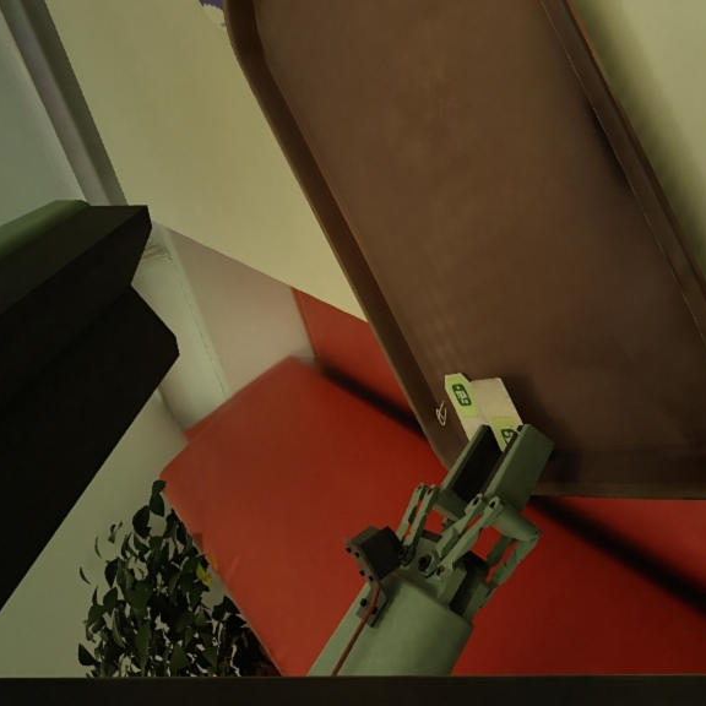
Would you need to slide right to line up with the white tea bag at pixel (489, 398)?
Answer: yes
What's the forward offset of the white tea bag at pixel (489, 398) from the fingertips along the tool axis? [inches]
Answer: Around 10.7in forward.
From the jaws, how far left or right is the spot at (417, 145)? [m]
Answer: Maybe 0.012m left.
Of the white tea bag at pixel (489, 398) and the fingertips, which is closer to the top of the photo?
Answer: The fingertips are closer to the top edge than the white tea bag at pixel (489, 398).
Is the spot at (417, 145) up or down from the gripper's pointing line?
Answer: The gripper should go down.
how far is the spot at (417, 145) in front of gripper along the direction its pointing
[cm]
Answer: 32.7cm forward.
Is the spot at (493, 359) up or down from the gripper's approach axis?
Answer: Move the gripper down.
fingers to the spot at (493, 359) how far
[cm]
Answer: Around 34.9cm to the spot at (493, 359).
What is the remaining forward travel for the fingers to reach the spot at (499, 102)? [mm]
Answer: Approx. 263mm.
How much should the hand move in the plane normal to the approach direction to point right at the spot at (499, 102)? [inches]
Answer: Move the gripper 1.2in right and 0.6in down.
